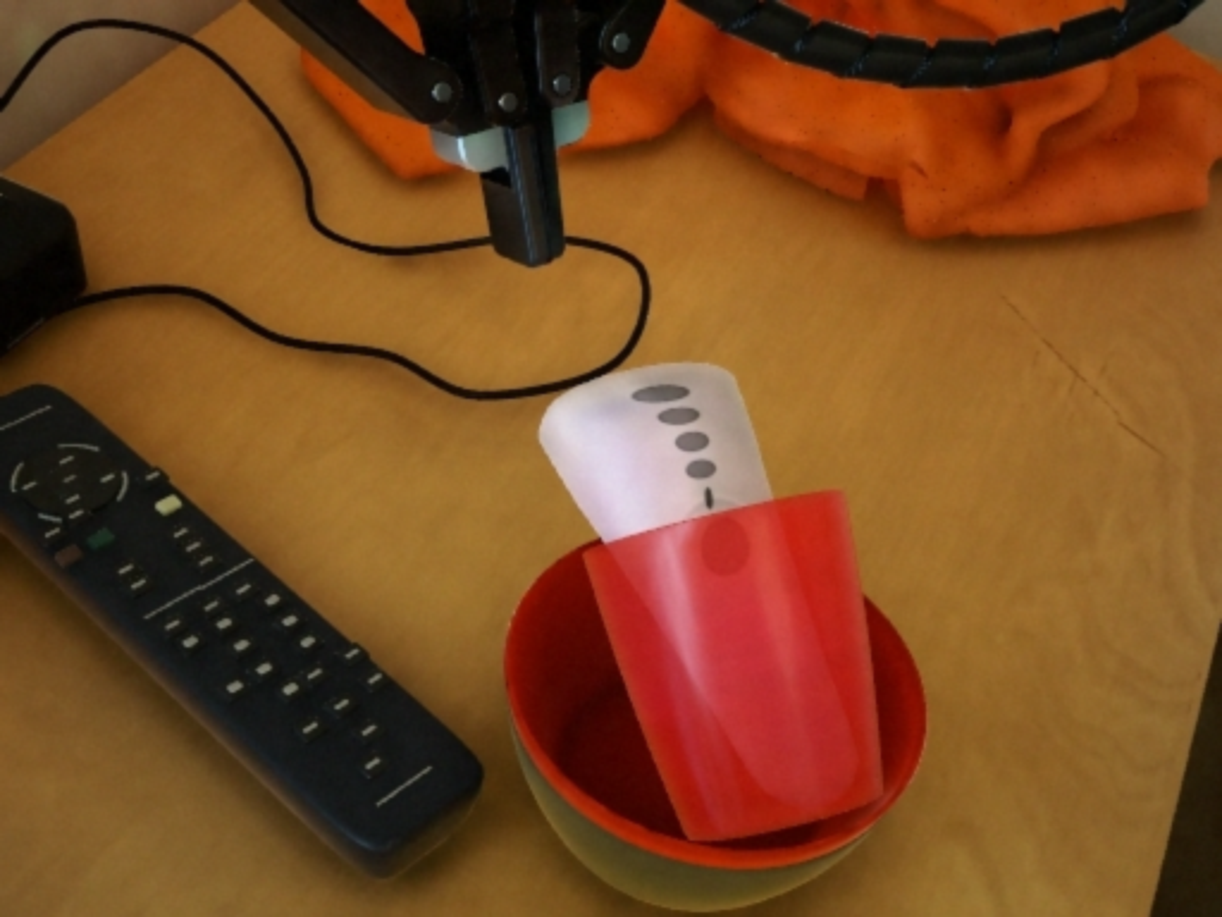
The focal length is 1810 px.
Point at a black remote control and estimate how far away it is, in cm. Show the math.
Location: (201, 583)
Edge pixels: (161, 685), (269, 569)
Size in the image = sqrt((269 - 161)**2 + (685 - 569)**2) = 158 px
Physical size ~ 4.7 cm
Depth = focal length * physical size / size in the image = 1810 * 4.7 / 158 = 53.8 cm
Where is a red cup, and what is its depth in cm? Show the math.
Location: (731, 734)
Edge pixels: (711, 513), (789, 825)
Size in the image = sqrt((789 - 711)**2 + (825 - 513)**2) = 322 px
Physical size ~ 8.3 cm
Depth = focal length * physical size / size in the image = 1810 * 8.3 / 322 = 46.7 cm
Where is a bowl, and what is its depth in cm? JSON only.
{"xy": [705, 882], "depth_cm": 47.0}
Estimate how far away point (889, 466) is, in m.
0.665
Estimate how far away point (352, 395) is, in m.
0.648
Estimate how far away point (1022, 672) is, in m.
0.598
